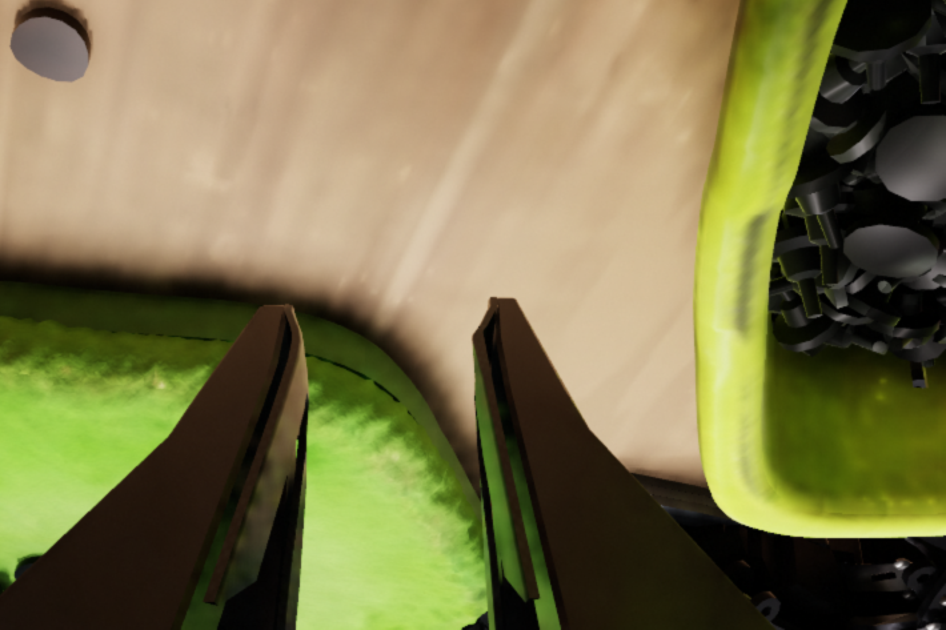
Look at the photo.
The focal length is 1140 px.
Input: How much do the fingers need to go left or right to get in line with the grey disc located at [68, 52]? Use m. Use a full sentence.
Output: Taken left-right from the claw, the grey disc located at [68, 52] is located 0.062 m left.
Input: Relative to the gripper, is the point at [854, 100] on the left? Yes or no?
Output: No.
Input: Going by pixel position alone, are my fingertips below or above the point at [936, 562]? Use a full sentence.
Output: In the image, the fingertips are above the point at [936, 562].
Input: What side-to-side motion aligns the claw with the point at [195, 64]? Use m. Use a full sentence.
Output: I need to move sideways to line up with the point at [195, 64], and the move is 0.040 m left.
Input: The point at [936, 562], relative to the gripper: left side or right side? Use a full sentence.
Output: To center on the point at [936, 562], the arm must translate right.
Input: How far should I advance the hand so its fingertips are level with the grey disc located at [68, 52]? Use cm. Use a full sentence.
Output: The remaining forward travel before the fingers are even with the grey disc located at [68, 52] is 7.9 cm.
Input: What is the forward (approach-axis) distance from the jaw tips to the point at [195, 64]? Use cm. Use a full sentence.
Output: Moving straight along its axis, the tool tip reaches the level of the point at [195, 64] after 8.4 cm.
